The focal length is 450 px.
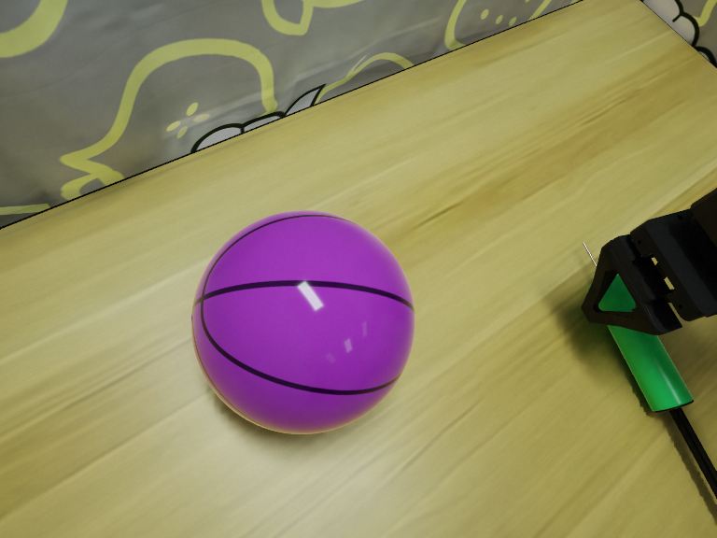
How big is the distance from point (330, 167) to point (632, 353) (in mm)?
296

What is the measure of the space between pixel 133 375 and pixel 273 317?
15.5 centimetres

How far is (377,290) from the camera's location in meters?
0.225

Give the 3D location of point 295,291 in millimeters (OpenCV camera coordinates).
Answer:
(-30, 11, 210)

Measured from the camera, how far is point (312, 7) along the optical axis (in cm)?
36.3

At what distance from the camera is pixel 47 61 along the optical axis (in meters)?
0.248

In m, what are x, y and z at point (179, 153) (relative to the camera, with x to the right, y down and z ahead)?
(-0.168, -0.108, 0.420)

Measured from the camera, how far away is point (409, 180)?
1.355 ft

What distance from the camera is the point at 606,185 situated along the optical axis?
457 mm

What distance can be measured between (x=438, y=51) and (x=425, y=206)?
0.226 m

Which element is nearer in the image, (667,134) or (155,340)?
(155,340)

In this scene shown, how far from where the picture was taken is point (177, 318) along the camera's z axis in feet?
1.063

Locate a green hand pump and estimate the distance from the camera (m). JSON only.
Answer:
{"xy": [667, 391], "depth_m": 0.342}

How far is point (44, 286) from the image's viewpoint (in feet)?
1.036

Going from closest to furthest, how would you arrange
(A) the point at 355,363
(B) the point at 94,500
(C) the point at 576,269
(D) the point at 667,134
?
1. (A) the point at 355,363
2. (B) the point at 94,500
3. (C) the point at 576,269
4. (D) the point at 667,134

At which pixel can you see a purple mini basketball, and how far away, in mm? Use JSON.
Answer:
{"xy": [302, 314], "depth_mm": 208}

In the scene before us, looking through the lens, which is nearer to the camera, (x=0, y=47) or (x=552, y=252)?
(x=0, y=47)

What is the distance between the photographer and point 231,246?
0.780 feet

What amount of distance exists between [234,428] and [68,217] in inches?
8.03
